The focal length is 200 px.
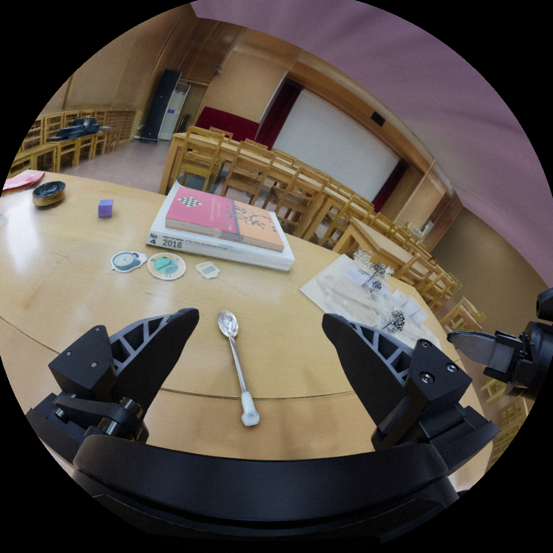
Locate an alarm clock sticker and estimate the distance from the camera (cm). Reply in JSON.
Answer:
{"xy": [129, 262], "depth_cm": 24.1}

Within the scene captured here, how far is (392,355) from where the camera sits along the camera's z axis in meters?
0.066

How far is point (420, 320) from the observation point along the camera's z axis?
19.49 inches

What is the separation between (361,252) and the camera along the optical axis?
55.5cm

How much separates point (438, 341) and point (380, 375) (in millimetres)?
761

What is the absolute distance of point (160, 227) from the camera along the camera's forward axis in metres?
0.285

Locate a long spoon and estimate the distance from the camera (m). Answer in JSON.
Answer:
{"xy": [226, 323], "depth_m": 0.254}

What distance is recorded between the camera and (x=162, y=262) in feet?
0.906

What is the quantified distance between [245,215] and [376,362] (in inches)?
15.60

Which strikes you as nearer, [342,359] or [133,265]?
[342,359]

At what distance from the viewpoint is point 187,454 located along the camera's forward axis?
0.011 metres

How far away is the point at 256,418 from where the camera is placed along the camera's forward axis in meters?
0.169

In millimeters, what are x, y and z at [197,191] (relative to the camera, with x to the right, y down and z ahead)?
(-181, -193, 400)

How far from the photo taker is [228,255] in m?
0.345

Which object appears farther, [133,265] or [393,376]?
[133,265]

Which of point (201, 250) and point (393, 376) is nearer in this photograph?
point (393, 376)

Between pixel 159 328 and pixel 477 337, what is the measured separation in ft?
0.823

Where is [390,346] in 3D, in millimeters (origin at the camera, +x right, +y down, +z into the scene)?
(52, 32, 76)

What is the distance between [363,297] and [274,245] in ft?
0.854
